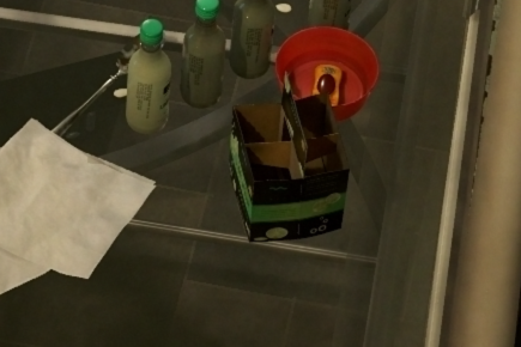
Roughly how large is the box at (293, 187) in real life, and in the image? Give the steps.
True size ~ 15.7 cm
Opposite edges: (272, 103), (306, 238)
Apparent size = sqrt((306 - 272)**2 + (238 - 103)**2) = 139 px
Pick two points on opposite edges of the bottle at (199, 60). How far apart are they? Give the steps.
True size ~ 4.8 cm
Opposite edges: (182, 59), (223, 62)
Apparent size = sqrt((223 - 182)**2 + (62 - 59)**2) = 41 px
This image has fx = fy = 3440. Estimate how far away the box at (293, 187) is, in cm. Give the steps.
Distance from the camera = focal length * true size / apparent size = 3440 * 15.7 / 139 = 388.5 cm
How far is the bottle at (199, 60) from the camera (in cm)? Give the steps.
Distance from the camera = focal length * true size / apparent size = 3440 * 4.8 / 41 = 402.7 cm
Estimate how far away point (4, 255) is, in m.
3.809
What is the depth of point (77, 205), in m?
3.861
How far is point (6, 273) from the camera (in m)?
3.793
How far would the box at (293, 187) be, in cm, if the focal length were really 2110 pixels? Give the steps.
Distance from the camera = focal length * true size / apparent size = 2110 * 15.7 / 139 = 238.3 cm
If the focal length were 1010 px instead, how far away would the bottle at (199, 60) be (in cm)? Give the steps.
Distance from the camera = focal length * true size / apparent size = 1010 * 4.8 / 41 = 118.2 cm
